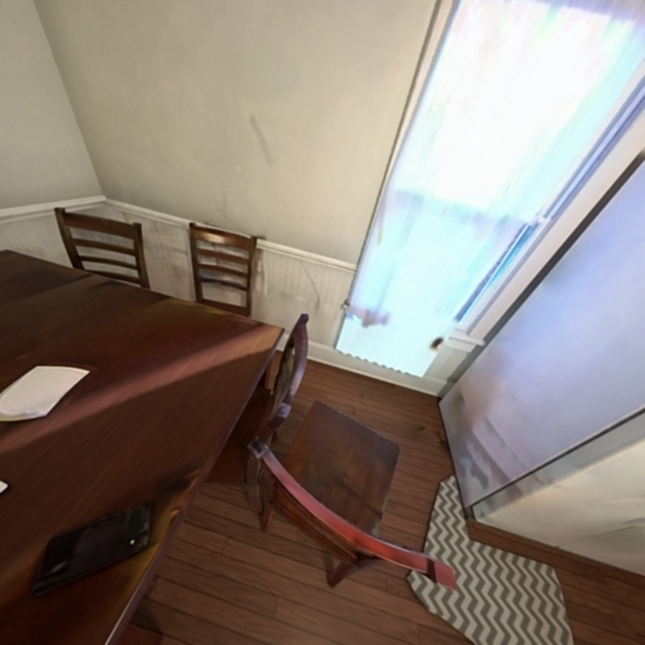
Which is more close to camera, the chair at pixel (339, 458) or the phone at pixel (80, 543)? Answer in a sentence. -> Comparing how far the chair at pixel (339, 458) and the phone at pixel (80, 543) are from the camera, the nearer is the phone.
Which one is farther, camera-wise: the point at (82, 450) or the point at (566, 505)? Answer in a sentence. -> Of the point at (82, 450) and the point at (566, 505), the one sitting further away is the point at (566, 505).
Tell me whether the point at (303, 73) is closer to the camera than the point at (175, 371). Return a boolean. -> False
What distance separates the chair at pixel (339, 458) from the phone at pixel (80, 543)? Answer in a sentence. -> As the crow flies, the chair at pixel (339, 458) to the phone at pixel (80, 543) is 77.3 centimeters.
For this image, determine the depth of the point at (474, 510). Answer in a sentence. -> The depth of the point at (474, 510) is 120.1 centimeters.
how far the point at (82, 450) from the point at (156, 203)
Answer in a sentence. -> The estimated distance from the point at (156, 203) to the point at (82, 450) is 152.3 centimeters.
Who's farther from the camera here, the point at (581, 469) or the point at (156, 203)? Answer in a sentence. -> Of the pair the point at (581, 469) and the point at (156, 203), the one farther out is the point at (156, 203).
